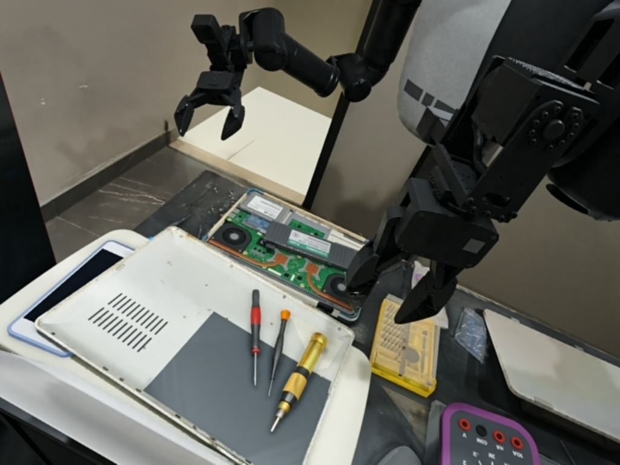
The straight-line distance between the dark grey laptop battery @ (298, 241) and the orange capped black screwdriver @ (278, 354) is 32 cm.
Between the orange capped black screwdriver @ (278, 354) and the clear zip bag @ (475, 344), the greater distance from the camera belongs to the clear zip bag.
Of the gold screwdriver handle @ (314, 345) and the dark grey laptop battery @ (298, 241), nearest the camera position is the gold screwdriver handle.
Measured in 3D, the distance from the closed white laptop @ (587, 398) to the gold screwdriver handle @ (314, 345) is 53 cm.
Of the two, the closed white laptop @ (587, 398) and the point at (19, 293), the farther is the closed white laptop @ (587, 398).
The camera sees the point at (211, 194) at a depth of 80 cm.
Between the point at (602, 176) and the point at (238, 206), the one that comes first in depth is the point at (602, 176).
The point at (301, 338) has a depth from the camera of 47 cm.
